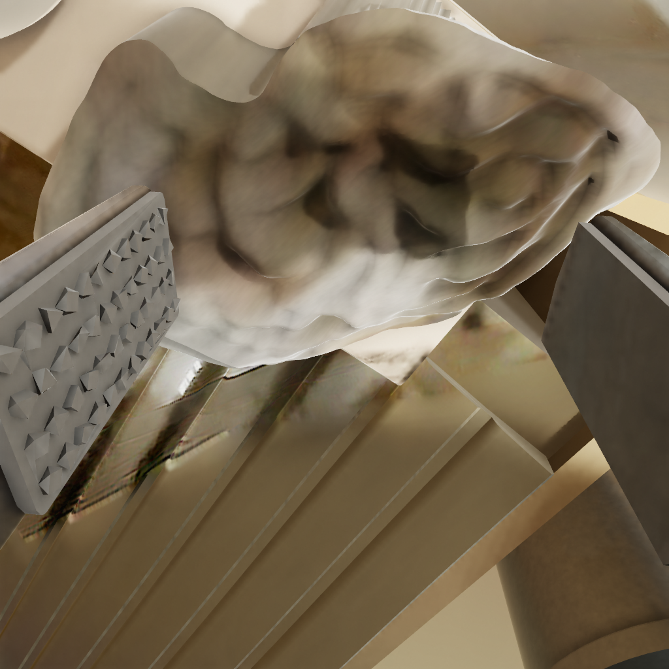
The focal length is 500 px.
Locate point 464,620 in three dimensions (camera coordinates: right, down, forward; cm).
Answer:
(22.5, 49.5, 86.0)

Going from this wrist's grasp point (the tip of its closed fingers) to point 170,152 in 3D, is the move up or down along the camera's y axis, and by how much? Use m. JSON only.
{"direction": "up", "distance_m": 0.030}

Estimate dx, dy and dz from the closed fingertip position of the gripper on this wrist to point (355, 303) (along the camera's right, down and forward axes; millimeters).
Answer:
(0, 4, 36)

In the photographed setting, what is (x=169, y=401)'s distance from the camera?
0.26m

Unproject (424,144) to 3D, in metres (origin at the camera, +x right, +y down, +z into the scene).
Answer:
(0.020, -0.042, 0.108)

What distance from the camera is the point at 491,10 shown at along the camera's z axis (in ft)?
1.04

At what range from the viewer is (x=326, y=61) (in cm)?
10.6

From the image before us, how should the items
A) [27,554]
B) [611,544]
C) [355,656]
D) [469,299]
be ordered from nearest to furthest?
[469,299]
[355,656]
[611,544]
[27,554]

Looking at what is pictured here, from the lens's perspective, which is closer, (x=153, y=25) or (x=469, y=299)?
(x=153, y=25)

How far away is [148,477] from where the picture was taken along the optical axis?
0.914ft

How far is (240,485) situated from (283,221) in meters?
0.17

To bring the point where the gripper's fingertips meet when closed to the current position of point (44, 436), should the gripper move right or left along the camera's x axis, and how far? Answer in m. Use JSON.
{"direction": "left", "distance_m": 0.038}

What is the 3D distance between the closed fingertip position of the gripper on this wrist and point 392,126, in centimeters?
3.8

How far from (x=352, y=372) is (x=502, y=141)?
12.7cm

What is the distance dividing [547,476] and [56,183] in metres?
0.18

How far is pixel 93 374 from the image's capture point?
0.07 metres

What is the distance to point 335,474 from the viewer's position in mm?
228

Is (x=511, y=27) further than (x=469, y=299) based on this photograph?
Yes

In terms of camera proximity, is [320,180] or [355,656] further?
[355,656]

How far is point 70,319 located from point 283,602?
0.23 metres

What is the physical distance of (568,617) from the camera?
29.3 cm

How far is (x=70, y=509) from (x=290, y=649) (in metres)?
0.17

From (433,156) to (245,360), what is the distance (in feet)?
0.24

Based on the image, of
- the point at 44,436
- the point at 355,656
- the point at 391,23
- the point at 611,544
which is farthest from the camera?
the point at 611,544

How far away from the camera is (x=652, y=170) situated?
13.3cm

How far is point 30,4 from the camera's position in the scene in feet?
0.38

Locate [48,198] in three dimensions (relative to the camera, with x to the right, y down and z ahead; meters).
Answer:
(-0.067, -0.032, 0.116)
